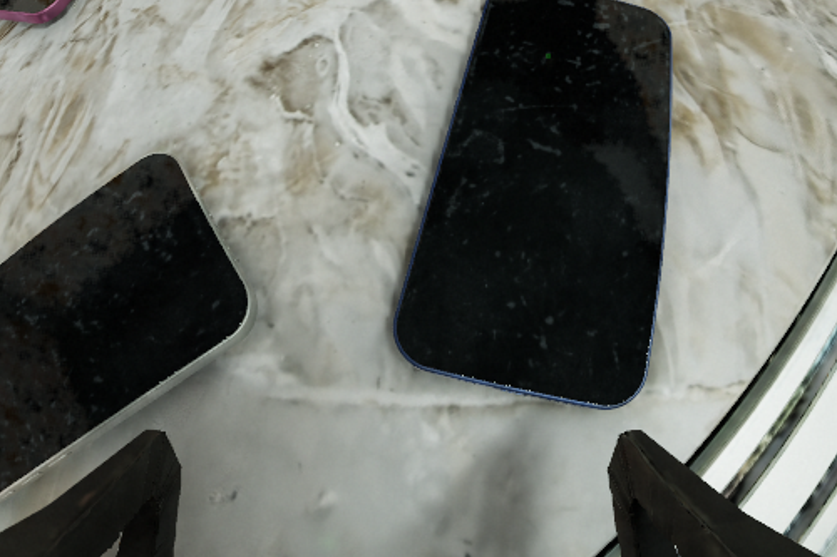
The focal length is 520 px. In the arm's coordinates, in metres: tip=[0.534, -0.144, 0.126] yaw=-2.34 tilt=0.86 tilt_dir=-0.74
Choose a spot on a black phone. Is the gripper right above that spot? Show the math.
Black phone: at (581, 268)
Spot straight below the gripper: (404, 456)
Offset right in the picture: about 0.050 m
Offset up in the picture: about 0.051 m
Picture right, in the arm's axes = (cos(yaw), sin(yaw)) = (cos(-2.34), sin(-2.34)) = (-0.696, -0.718)
Picture up, in the arm's axes = (-sin(yaw), cos(yaw)) = (0.718, -0.696)
Move = offset right * picture right + offset up * picture up = 0.050 * (-0.696, -0.718) + 0.051 * (0.718, -0.696) = (0.002, -0.071) m
Goal = tip + move = (0.534, -0.144) + (0.002, -0.071) = (0.536, -0.215) m
Length of the move = sqrt(0.002^2 + (-0.071)^2) = 0.071 m
Lined up (within 0.02 m)? 0.071 >= 0.02, so no
